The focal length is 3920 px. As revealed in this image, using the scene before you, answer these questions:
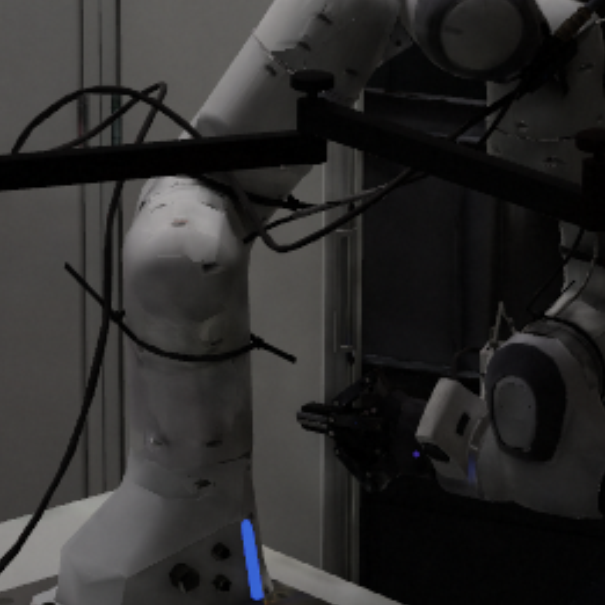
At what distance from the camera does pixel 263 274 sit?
12.887ft

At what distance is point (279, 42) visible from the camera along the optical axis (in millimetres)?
3395

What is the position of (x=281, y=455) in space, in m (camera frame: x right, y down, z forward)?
(-0.021, 0.153, 3.931)

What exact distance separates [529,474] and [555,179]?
0.864 meters

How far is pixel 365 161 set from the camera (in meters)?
4.290

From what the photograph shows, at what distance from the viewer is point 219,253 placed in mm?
3379

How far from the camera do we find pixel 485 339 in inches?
168.81

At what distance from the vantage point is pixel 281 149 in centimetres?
298.1

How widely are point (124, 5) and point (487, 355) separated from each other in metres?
0.744

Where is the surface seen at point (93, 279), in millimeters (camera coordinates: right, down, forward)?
(-234, -26, 4390)

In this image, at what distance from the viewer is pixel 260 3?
385.0cm

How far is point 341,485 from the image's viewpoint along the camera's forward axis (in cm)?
383.2

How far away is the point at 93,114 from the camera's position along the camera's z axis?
4.331 metres

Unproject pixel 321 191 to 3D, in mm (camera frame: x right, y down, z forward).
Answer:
(18, -106, 3746)
